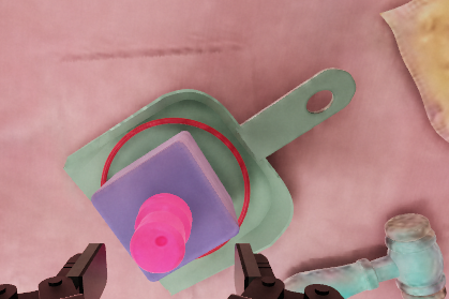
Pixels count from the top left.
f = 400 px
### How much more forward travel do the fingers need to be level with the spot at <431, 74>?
Approximately 10.9cm.

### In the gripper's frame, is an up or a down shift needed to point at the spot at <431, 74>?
Up.

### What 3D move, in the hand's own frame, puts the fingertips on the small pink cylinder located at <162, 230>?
0.4cm to the left, 1.4cm up, 0.7cm forward.

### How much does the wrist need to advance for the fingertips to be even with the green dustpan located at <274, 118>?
Approximately 9.3cm.

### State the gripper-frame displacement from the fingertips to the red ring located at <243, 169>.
4.8cm to the right, 2.2cm up, 11.5cm forward.

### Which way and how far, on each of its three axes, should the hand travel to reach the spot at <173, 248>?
0.1cm to the right, 0.5cm up, 0.6cm forward.

